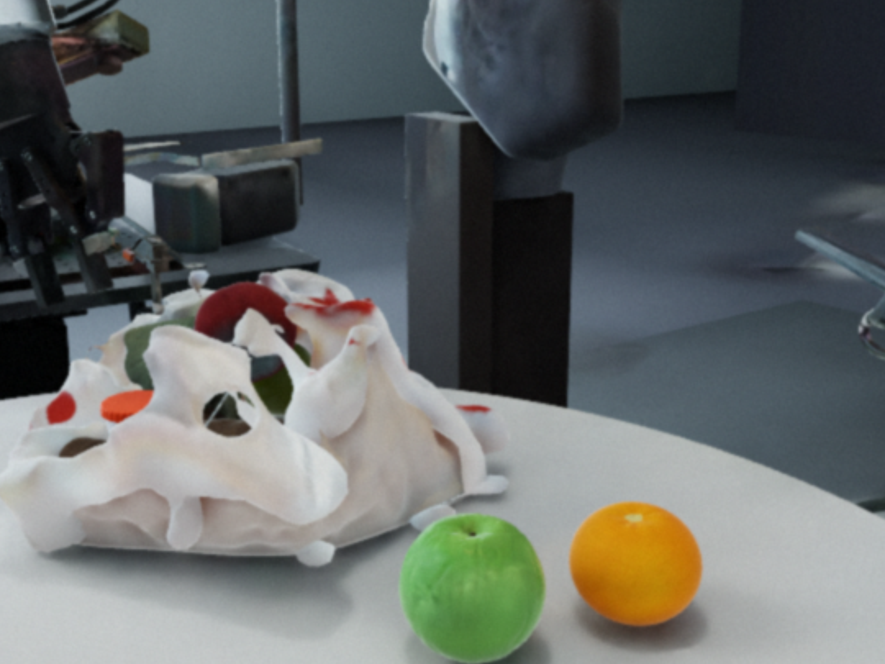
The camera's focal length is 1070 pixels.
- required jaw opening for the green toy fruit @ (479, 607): 7.6 cm
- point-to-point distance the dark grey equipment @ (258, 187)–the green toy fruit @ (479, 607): 81.9 cm
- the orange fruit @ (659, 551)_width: 7.2 cm
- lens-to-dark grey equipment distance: 128.2 cm
